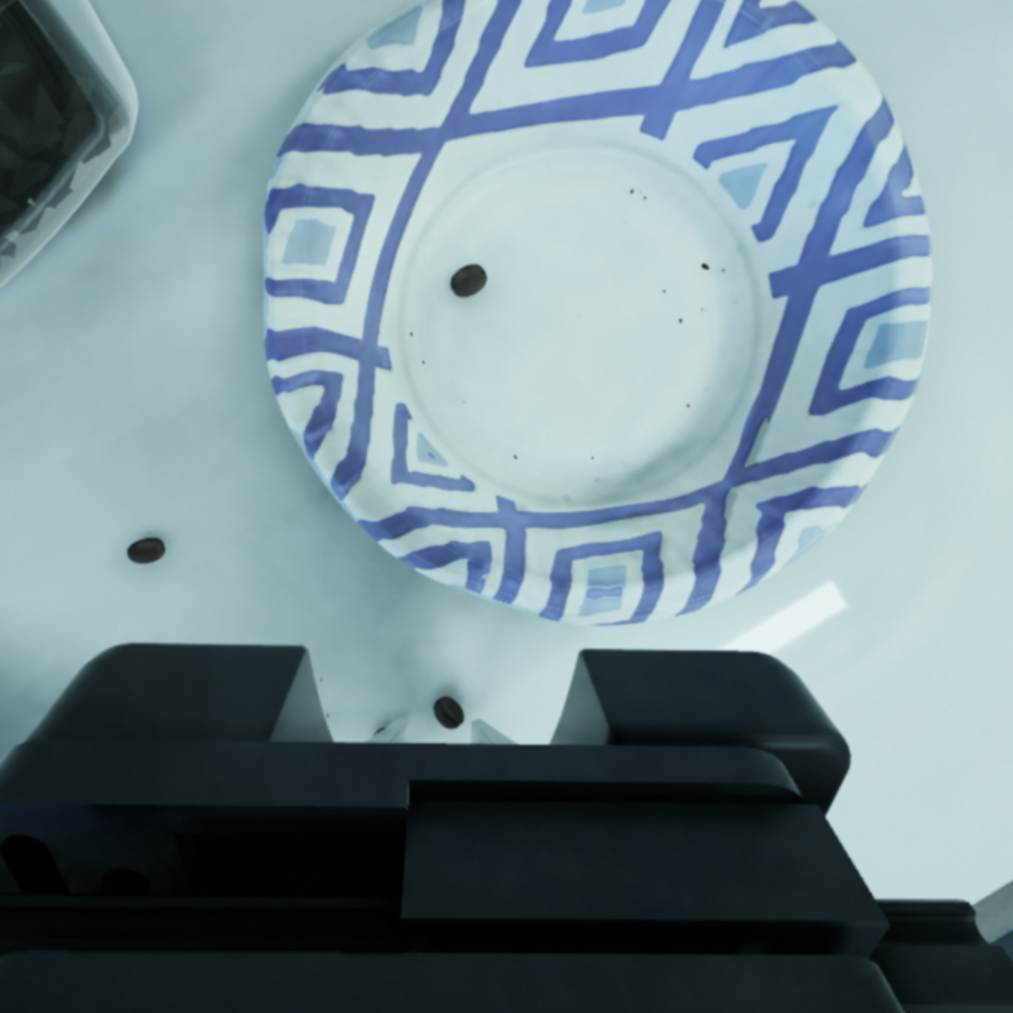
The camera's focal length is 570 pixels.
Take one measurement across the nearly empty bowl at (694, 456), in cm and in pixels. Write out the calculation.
Actual span ≈ 14.7 cm
Edges: (263, 283), (931, 283)
Span in pixels = 931 − 263 = 668 px
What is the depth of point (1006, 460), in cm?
16.7
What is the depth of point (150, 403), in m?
0.159
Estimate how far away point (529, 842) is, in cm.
3.7
